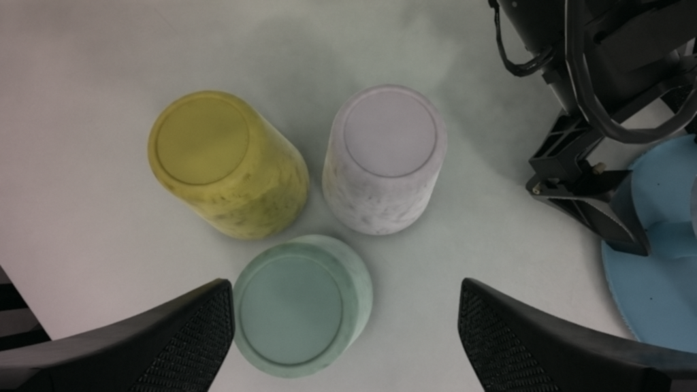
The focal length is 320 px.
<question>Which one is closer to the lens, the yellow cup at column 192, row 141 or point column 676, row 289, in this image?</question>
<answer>The yellow cup at column 192, row 141.</answer>
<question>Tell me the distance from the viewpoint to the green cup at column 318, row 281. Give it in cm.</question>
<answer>~14.1 centimetres.</answer>
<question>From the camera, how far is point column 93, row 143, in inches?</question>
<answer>~9.7 inches.</answer>
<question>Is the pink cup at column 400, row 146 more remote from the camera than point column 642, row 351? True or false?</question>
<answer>True.</answer>
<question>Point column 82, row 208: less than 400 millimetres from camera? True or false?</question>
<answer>True.</answer>
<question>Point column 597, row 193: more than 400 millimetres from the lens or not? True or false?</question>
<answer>False.</answer>
